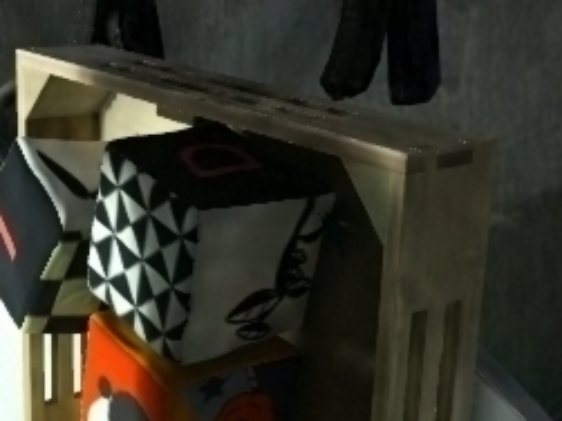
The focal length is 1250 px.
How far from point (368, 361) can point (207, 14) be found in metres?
1.344

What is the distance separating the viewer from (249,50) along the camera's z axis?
1797 millimetres

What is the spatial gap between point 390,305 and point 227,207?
9.1 cm

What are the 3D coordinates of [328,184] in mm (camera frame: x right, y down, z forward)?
(22, -12, 572)

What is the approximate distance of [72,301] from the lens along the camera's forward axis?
64.5cm

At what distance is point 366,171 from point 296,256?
97 mm

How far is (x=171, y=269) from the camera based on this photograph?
0.548 m

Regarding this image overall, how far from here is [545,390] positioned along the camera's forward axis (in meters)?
1.460

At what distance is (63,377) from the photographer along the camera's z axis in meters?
0.751

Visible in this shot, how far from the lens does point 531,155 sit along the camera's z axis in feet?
4.691

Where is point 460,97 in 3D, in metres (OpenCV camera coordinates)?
(0.215, -0.135, 1.502)

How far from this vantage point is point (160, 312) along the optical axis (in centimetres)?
56.2

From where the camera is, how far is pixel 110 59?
2.193 ft

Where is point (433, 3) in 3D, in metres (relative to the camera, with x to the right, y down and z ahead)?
(0.074, -0.100, 0.609)

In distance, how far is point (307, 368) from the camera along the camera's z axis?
2.002ft

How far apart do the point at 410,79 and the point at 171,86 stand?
0.115 meters

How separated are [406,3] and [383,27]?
0.020 m

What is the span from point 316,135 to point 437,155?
0.054 metres
